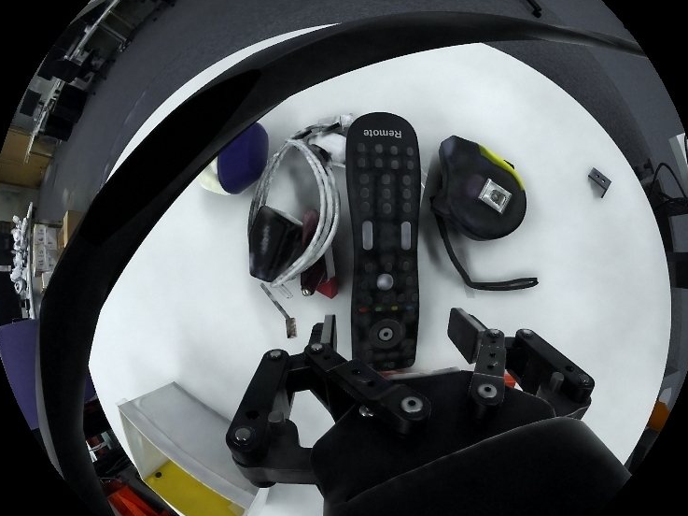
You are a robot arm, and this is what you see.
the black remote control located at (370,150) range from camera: 15.0 cm
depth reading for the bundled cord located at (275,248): 17.4 cm
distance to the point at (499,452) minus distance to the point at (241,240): -20.9 cm
